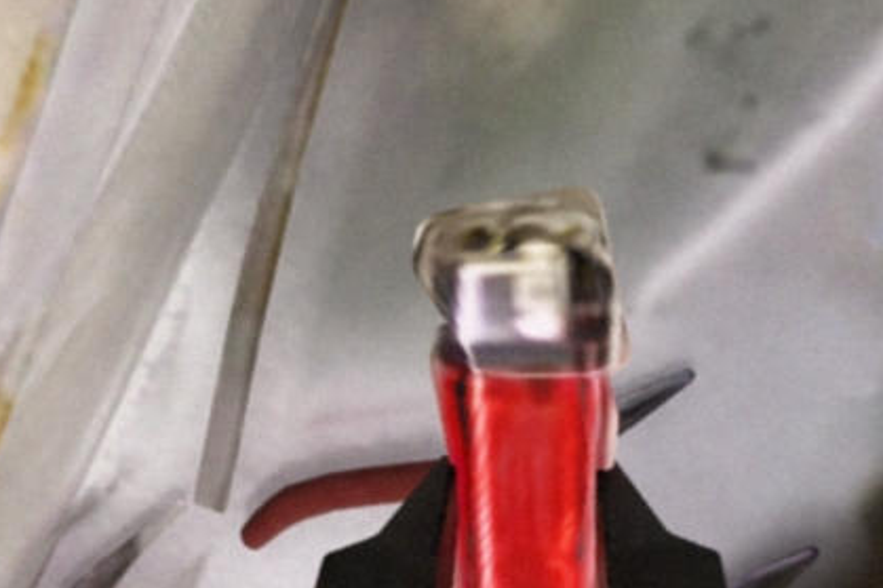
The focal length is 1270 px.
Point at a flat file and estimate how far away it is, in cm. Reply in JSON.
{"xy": [270, 220], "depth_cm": 28.3}
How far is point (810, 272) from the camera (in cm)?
25.8
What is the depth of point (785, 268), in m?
0.259
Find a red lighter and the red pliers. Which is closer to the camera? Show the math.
Red lighter: pixel (506, 399), depth ≈ 16.4 cm
Red pliers: pixel (300, 496), depth ≈ 30.7 cm
Depths: 16.4 < 30.7
Closer: red lighter
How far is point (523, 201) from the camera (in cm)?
15.7
